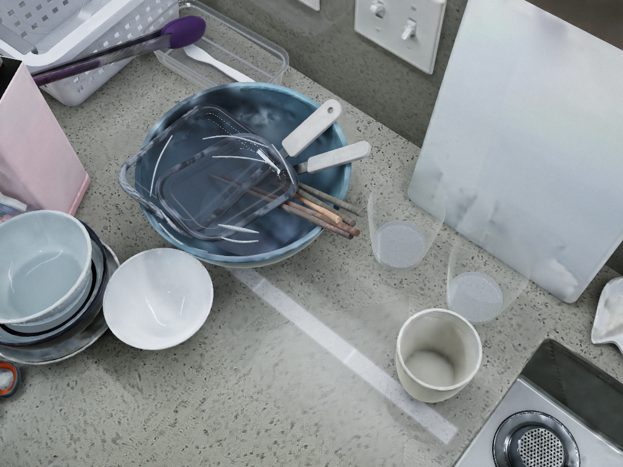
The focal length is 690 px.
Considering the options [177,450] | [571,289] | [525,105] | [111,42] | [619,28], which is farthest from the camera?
[111,42]

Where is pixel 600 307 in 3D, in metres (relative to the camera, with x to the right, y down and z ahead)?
(0.343, 0.089, 0.817)

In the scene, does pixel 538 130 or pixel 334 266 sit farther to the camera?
pixel 334 266

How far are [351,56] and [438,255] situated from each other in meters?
0.288

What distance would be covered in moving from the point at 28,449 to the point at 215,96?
1.558ft

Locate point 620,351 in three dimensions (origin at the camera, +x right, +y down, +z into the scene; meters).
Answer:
(0.366, 0.140, 0.813)

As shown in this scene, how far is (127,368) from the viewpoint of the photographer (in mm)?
815

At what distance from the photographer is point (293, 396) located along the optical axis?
79.5 cm

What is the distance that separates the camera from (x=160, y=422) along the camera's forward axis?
2.571ft

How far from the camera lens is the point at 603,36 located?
0.864 feet

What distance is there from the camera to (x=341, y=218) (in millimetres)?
753

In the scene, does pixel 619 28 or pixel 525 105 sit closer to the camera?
pixel 619 28

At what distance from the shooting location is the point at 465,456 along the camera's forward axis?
0.906m

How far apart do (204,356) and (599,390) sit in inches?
18.89

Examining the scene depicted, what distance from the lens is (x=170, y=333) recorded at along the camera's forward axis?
0.823 m

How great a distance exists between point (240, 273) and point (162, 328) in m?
0.118

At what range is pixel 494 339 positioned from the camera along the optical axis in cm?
82.3
